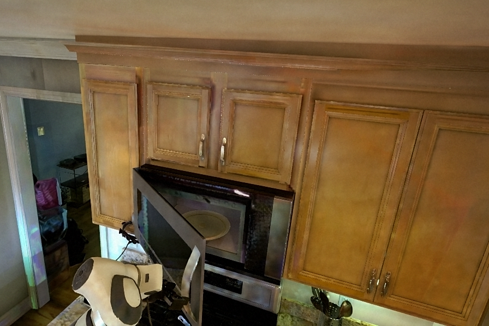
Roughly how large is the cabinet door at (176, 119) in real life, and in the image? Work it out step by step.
True size ~ 36.9 cm
Opposite edges: (175, 162), (178, 84)
Apparent size = sqrt((178 - 175)**2 + (162 - 84)**2) = 78 px
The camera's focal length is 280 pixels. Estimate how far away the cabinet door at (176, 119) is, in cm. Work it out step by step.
Distance from the camera = focal length * true size / apparent size = 280 * 36.9 / 78 = 132.5 cm
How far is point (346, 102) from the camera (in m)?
1.04
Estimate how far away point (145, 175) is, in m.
1.34
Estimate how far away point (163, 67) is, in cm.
125.9
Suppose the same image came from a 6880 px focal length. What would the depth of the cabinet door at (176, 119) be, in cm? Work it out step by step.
Distance from the camera = focal length * true size / apparent size = 6880 * 36.9 / 78 = 3254.8 cm
